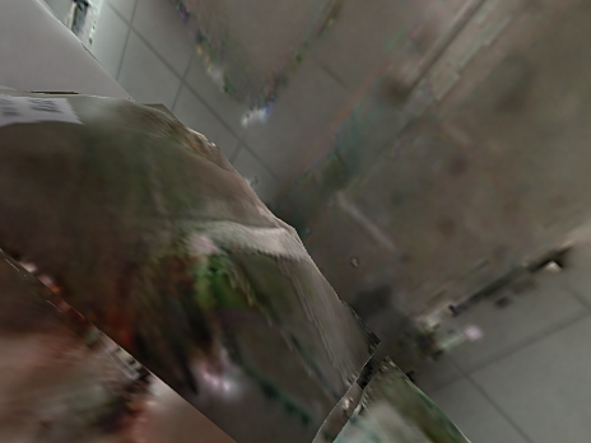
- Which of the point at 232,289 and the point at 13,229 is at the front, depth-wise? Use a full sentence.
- Out of the point at 232,289 and the point at 13,229, closest to the camera is the point at 13,229.
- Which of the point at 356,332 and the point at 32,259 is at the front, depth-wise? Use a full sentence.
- Out of the point at 356,332 and the point at 32,259, closest to the camera is the point at 32,259.
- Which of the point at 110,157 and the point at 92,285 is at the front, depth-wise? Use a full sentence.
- Out of the point at 110,157 and the point at 92,285, closest to the camera is the point at 92,285.
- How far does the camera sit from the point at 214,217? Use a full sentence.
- Looking through the camera, the point at 214,217 is about 114 mm away.
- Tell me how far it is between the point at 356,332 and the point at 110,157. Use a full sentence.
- The straight-line distance between the point at 356,332 and the point at 110,157 is 122 mm.
